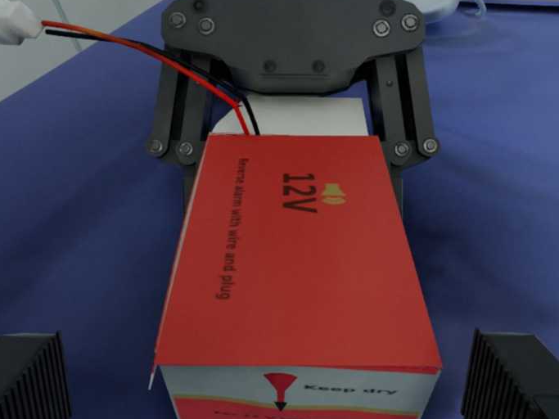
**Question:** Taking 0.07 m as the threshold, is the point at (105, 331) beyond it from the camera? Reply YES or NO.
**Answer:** YES

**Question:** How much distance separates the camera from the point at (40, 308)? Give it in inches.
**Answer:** 6.0 in or so.

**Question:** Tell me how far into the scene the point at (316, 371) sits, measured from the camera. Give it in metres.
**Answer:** Maybe 0.089 m.

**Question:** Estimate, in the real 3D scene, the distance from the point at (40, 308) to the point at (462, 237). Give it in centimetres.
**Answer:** It comes to 15.5 cm.

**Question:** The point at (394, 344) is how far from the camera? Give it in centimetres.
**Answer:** The camera is 8.9 cm from the point at (394, 344).

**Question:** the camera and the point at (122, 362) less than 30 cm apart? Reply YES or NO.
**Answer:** YES

